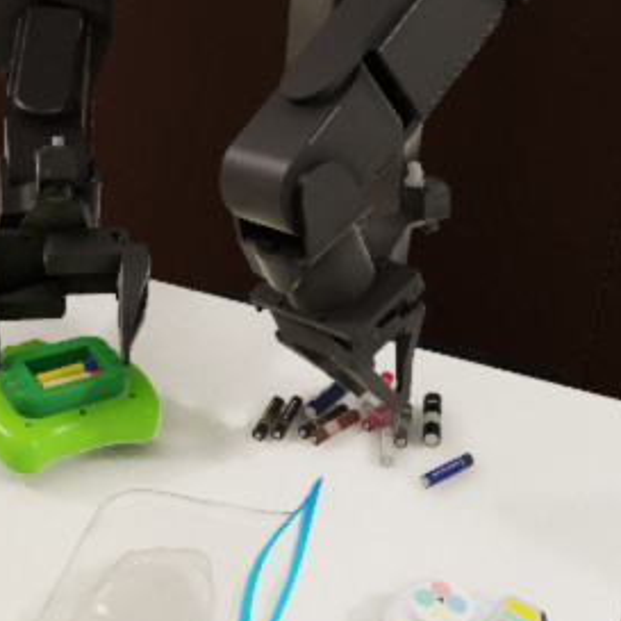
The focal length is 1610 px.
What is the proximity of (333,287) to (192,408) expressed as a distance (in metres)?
0.226

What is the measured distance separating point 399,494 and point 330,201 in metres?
0.253

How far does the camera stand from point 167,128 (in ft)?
7.832

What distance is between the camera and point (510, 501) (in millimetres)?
1111

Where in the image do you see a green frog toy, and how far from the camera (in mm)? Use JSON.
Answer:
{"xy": [1, 410], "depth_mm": 1087}

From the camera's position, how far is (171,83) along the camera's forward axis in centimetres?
234.5

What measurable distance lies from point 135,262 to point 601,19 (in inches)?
44.20

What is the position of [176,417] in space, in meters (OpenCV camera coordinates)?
(-0.095, 0.076, 1.160)

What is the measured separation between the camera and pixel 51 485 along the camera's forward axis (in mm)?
1088

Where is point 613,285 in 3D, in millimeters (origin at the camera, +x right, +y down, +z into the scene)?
(431, -36, 2278)

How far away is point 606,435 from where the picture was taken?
3.882ft

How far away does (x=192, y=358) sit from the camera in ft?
4.010

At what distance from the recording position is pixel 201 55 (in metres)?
2.306

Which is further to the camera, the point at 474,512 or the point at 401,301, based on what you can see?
the point at 474,512

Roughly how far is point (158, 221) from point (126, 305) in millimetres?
1361

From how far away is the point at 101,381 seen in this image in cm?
109.4
